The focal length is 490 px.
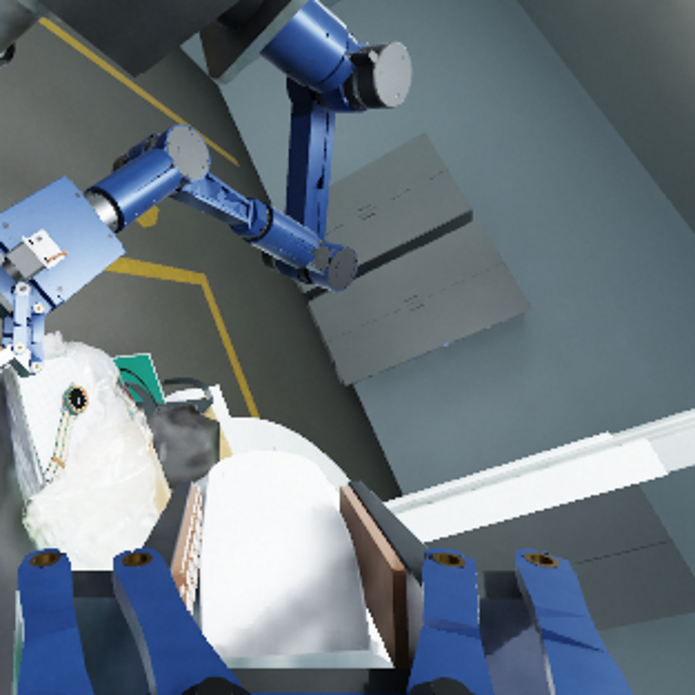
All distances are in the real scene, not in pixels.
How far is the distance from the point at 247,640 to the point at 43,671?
71 mm

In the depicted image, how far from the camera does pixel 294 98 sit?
708 mm

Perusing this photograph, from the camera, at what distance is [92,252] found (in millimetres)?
356

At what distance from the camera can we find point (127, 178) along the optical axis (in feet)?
1.276

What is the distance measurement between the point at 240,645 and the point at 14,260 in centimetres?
28.3

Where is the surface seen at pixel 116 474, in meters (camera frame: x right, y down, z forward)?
(-0.298, 0.151, 0.590)

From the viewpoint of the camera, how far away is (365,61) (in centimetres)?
60.2

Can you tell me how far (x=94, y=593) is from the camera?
0.094 meters

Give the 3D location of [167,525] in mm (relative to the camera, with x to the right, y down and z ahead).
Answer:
(-49, 43, 127)

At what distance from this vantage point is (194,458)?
691 millimetres

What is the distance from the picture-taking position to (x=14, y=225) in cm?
30.7

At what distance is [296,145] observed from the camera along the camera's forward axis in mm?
738

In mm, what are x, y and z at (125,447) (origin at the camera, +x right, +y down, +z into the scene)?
(-300, 123, 614)

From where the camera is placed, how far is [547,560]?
12.0cm
